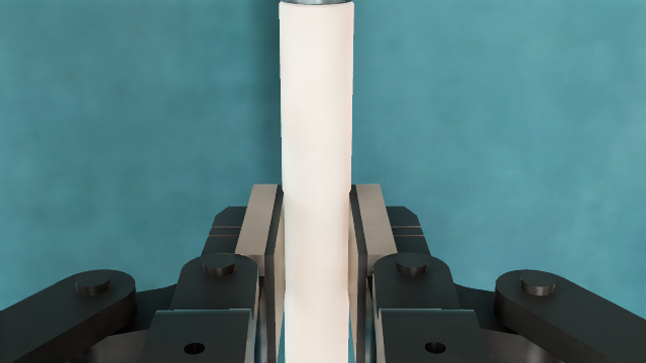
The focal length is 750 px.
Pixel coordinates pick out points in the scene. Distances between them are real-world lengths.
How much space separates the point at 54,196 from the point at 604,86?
0.164 meters

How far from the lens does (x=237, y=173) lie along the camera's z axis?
22.3 cm

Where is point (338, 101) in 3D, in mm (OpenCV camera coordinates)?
(3, -15, 142)

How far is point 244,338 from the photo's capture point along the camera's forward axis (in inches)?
3.53

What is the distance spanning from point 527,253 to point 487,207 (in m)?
0.021

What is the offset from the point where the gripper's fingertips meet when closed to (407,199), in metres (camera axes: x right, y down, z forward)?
(0.027, -0.007, 0.070)

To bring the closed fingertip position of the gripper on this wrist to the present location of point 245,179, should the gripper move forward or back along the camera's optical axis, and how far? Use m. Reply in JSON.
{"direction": "forward", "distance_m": 0.067}

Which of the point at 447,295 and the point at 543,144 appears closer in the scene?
the point at 447,295

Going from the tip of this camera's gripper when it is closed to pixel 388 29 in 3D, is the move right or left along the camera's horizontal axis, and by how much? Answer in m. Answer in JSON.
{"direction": "right", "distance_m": 0.019}

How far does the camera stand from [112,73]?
21.2 cm

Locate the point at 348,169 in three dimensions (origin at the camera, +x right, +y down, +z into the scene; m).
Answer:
(0.005, -0.002, 0.149)

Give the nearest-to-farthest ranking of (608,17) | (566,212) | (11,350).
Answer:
(11,350), (608,17), (566,212)

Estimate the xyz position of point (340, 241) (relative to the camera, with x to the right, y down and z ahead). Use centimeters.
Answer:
(0.4, 1.2, 15.2)

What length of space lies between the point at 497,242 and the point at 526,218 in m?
0.012

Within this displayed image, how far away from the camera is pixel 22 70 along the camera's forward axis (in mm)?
211

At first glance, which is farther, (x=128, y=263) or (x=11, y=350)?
(x=128, y=263)

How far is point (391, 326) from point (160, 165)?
0.143 metres

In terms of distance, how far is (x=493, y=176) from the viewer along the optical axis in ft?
0.736

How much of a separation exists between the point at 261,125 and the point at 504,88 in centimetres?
7.0

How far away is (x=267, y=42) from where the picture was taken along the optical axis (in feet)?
0.688

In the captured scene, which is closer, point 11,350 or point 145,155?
point 11,350

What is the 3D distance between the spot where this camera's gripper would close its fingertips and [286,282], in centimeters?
1.1

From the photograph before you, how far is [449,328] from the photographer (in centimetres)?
9.2

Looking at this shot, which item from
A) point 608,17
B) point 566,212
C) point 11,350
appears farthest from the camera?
point 566,212

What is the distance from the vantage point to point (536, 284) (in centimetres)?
11.0

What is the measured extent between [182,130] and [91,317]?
0.119m

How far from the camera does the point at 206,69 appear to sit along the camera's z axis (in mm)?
212
